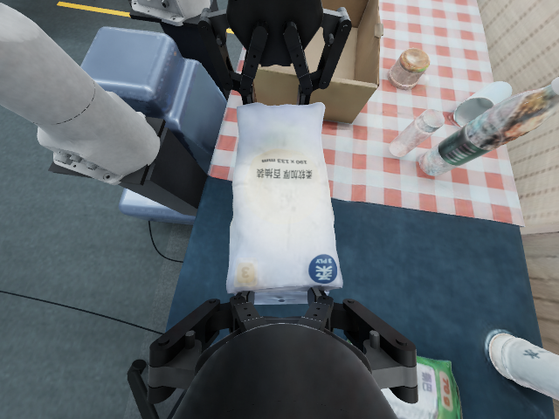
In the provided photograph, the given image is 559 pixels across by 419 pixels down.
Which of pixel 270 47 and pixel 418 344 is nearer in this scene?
pixel 270 47

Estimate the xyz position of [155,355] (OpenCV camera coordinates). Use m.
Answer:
(-0.061, 0.071, 0.086)

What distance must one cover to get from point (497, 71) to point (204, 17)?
102.8cm

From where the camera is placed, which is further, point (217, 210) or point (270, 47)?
point (217, 210)

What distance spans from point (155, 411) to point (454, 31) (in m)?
1.851

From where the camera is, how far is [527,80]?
577 mm

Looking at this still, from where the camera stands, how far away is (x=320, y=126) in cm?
20.3

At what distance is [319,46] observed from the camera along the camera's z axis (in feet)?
1.679

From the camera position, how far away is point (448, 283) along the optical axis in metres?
0.363

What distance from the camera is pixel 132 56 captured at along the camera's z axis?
446 millimetres

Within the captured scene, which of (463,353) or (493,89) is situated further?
(493,89)

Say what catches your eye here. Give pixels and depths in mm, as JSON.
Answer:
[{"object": "cylindrical container", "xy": [405, 142], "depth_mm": 387}, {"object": "bottle", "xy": [543, 104], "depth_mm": 242}, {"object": "jar", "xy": [400, 75], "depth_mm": 464}]

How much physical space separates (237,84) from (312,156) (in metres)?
0.123

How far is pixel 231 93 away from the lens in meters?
0.463

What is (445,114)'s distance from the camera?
1.540ft

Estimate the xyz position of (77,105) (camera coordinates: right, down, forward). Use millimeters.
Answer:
(-299, -154, 262)

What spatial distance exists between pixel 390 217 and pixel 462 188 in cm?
19.6

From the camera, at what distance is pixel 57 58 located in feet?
0.760
